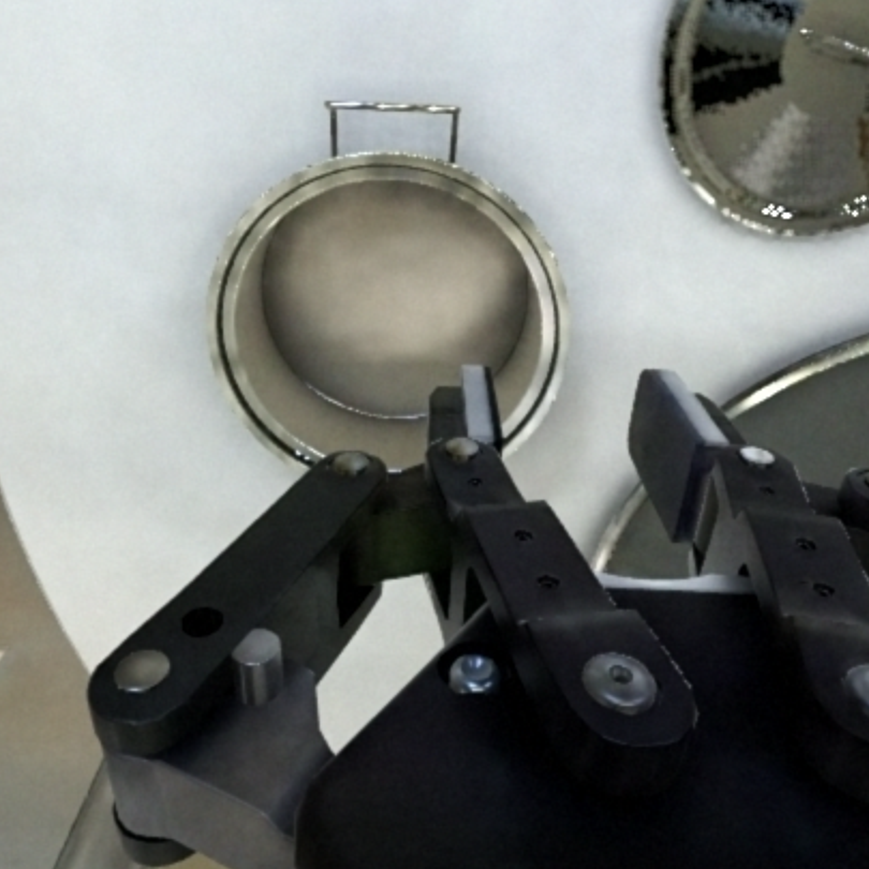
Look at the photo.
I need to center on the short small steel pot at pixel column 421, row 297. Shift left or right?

Left!

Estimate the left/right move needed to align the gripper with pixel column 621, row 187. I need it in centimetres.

It comes to 2.7cm right.

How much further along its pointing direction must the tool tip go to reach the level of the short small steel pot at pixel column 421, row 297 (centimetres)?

Close to 7.4cm.

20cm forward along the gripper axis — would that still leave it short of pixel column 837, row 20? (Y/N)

N

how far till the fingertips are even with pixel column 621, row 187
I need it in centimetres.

Looks like 7.5cm.

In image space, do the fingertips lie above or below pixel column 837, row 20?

In the image, the fingertips are below pixel column 837, row 20.

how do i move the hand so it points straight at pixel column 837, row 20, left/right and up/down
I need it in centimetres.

The move is 7.7cm right and 7.8cm up.

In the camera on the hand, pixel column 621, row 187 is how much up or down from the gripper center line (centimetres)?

Jog 3.5cm up.

